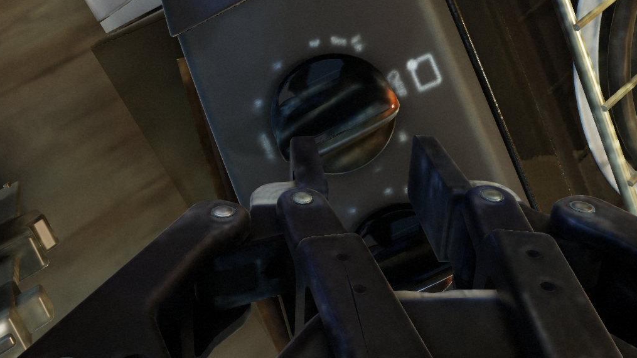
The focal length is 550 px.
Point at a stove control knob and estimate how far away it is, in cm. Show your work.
Pixel: (311, 97)
Endpoints: (274, 93), (392, 132)
Span in pixels = sqrt((392 - 274)**2 + (132 - 93)**2) = 124 px
True span ~ 5.3 cm
Depth = focal length * true span / span in pixels = 550 * 5.3 / 124 = 23.5 cm
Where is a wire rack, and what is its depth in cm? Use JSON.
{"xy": [562, 2], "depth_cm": 23.9}
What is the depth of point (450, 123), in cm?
24.1
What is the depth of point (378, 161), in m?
0.24
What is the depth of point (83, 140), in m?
1.00
